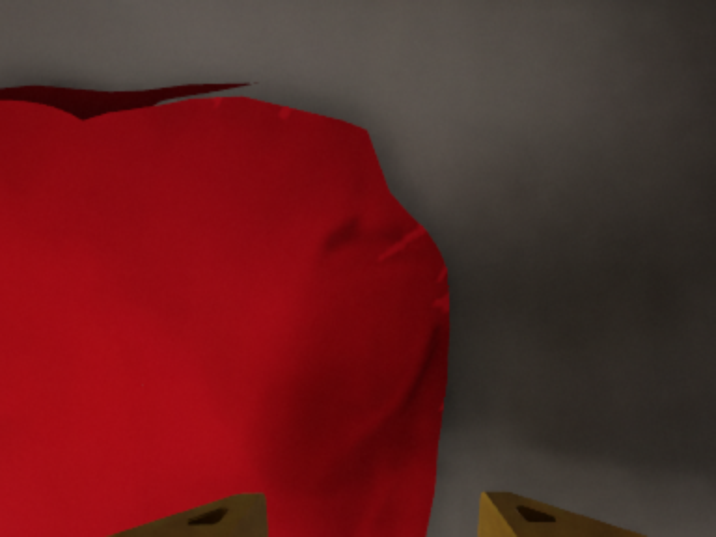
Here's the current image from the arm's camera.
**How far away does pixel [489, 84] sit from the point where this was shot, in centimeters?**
8.9 centimeters

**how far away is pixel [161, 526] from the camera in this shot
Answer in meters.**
0.072 meters

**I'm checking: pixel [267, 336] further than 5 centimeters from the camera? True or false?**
True

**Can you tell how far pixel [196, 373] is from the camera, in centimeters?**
9.6 centimeters

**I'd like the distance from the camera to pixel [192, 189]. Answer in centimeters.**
9.1 centimeters

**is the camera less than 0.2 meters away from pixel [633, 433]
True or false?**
True

